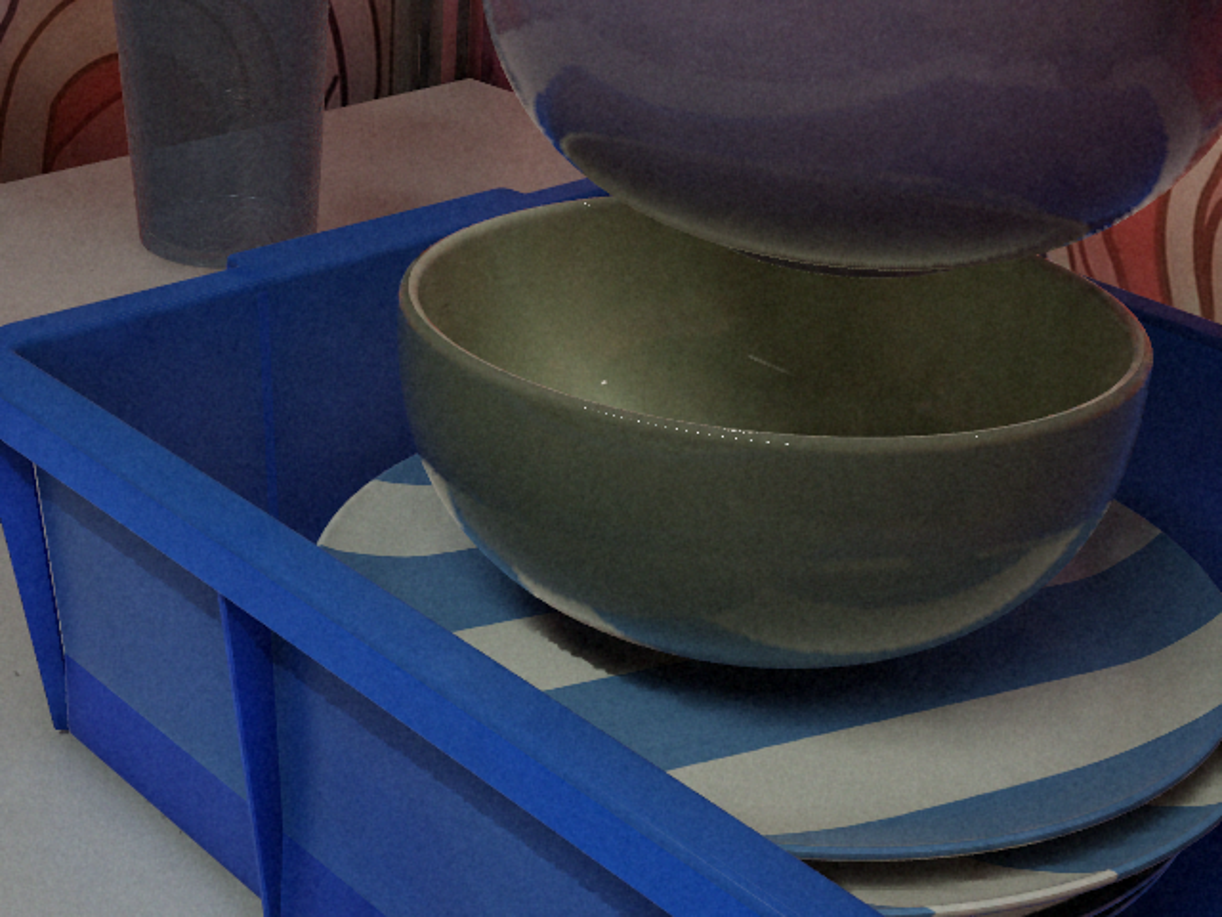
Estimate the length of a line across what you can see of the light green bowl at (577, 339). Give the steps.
Physical size ≈ 13.7 cm
Edge pixels: (403, 394), (1116, 491)
Size in pixels = sqrt((1116 - 403)^2 + (491 - 394)^2) = 720 px
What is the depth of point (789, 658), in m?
0.34
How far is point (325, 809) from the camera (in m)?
0.35
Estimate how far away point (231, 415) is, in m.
0.43
